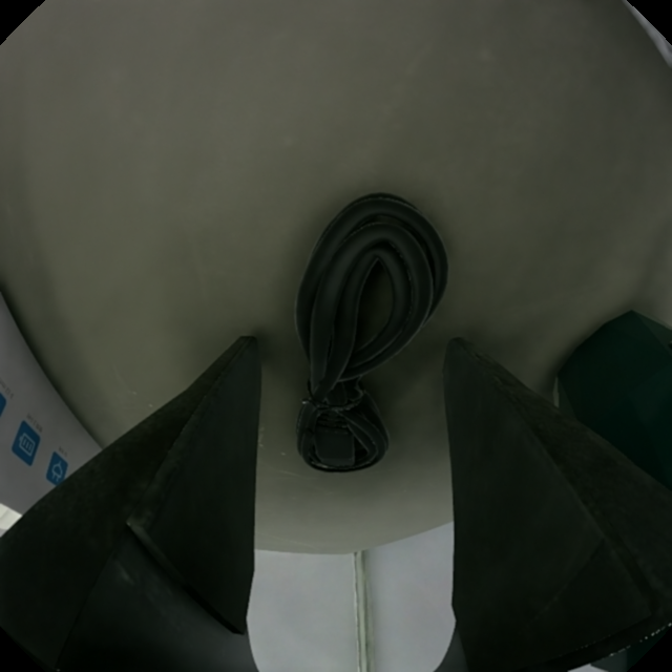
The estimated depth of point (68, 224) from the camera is 5.2 centimeters.
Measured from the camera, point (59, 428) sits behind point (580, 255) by 3.8 centimeters.
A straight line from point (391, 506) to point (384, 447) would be 14.5 centimeters long.
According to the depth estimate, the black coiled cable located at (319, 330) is 5.4 centimeters from the camera.
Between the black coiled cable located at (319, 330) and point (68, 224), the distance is 6.9 centimeters.
